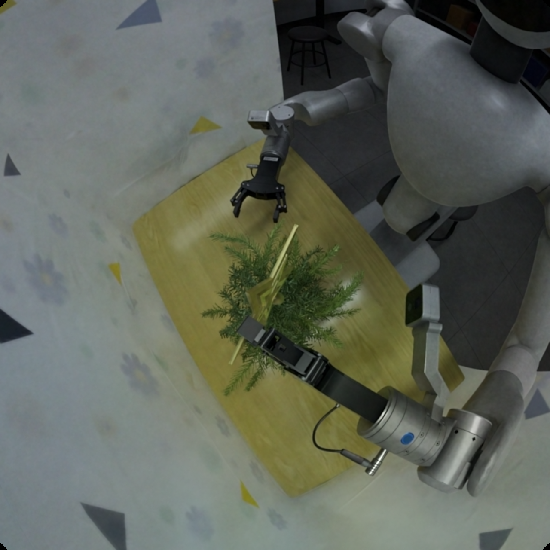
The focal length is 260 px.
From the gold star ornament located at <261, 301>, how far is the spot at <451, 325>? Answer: About 1.519 m.
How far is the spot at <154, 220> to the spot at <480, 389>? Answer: About 0.927 m.
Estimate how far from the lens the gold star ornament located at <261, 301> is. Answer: About 0.228 m.
